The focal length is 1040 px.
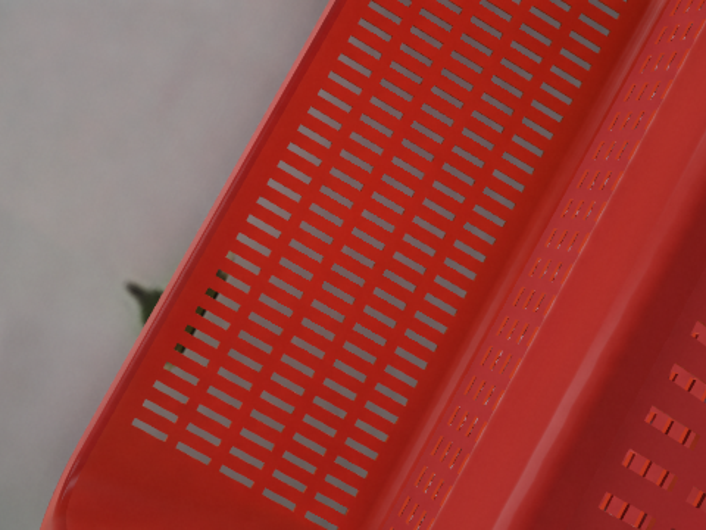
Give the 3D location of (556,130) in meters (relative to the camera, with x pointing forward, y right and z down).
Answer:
(0.382, 0.075, -0.049)

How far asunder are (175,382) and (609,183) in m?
0.164

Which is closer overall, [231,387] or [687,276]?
[687,276]

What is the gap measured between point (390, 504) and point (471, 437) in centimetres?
4.5

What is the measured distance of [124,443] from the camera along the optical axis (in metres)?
0.360

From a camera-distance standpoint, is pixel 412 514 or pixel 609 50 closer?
pixel 412 514

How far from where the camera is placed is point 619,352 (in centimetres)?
12.7

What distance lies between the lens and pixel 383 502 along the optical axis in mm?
371

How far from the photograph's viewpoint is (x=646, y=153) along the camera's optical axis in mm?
140

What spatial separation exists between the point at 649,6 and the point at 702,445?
0.853 feet

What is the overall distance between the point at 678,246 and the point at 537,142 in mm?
257

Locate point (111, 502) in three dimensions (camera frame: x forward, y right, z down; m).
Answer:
(0.354, -0.082, 0.081)

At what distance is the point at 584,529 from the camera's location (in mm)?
155

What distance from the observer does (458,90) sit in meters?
0.377

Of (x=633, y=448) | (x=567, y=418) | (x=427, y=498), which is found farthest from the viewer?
(x=427, y=498)

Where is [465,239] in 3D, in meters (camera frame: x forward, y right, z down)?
(0.377, 0.041, -0.009)

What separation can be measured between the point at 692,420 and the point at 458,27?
24.3cm

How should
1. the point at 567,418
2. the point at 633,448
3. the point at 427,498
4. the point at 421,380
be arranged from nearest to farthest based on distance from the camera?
1. the point at 567,418
2. the point at 633,448
3. the point at 427,498
4. the point at 421,380

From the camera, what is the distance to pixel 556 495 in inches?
4.98

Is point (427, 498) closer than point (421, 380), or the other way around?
point (427, 498)

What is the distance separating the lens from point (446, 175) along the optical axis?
376 mm

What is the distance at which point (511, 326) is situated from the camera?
1.185ft

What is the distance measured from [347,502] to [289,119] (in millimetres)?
138
